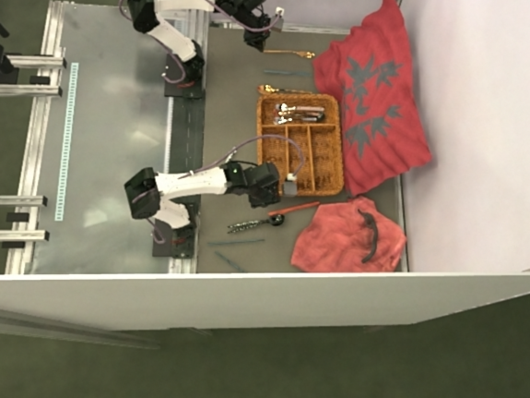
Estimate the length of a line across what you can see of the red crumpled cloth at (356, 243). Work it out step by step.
Actual size ≈ 33.6 cm
Endpoints: (311, 221), (397, 264)
Apparent size = √((397 − 311)² + (264 − 221)²) = 96 px
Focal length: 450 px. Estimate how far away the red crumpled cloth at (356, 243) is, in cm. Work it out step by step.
Distance from the camera = focal length × actual size ÷ apparent size = 450 × 33.6 ÷ 96 = 157.5 cm
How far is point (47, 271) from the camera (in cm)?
147.8
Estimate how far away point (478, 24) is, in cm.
113.7
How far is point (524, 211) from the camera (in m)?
0.930
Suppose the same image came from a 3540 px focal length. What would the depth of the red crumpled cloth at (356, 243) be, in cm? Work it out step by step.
Distance from the camera = focal length × actual size ÷ apparent size = 3540 × 33.6 ÷ 96 = 1239.0 cm
